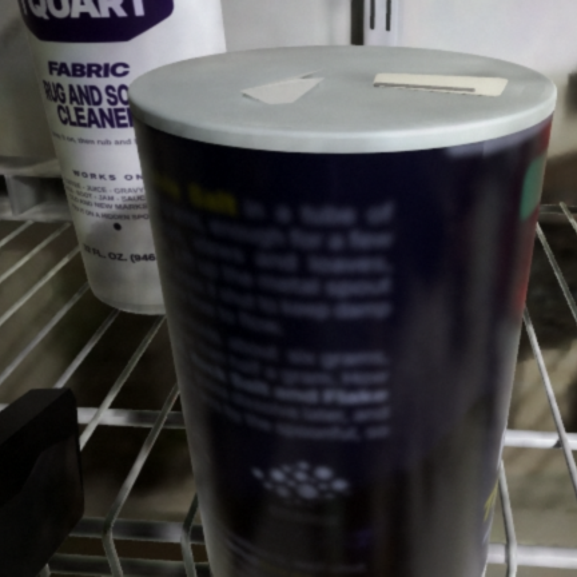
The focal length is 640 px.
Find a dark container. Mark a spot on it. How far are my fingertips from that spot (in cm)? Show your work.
Where the fingertips would meet: at (359, 412), depth ≈ 11.2 cm
Dark container: at (393, 341), depth ≈ 11.3 cm
Forward = object depth - fingertip depth = 11.3 - 11.2 = 0.1 cm
Right of the fingertips ≈ 0.6 cm
Down from the fingertips ≈ -1.2 cm
Total distance = sqrt(forward^2 + right^2 + down^2) = sqrt(0.1^2 + 0.6^2 + (-1.2)^2) = 1.3 cm
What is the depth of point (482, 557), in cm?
17.1
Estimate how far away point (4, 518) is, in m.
0.078
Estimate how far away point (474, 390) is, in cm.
12.9
